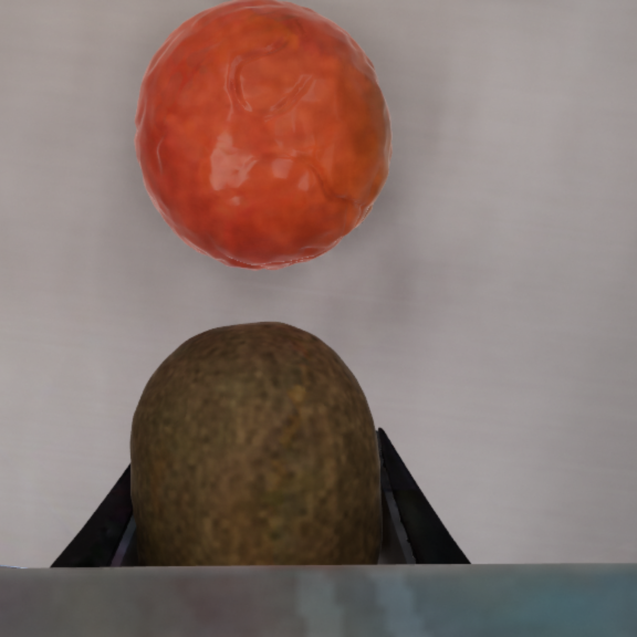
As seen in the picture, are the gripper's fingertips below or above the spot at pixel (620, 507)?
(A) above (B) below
A
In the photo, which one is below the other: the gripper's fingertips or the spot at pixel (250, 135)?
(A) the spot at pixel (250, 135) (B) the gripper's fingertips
B
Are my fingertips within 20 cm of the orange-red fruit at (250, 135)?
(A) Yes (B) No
A
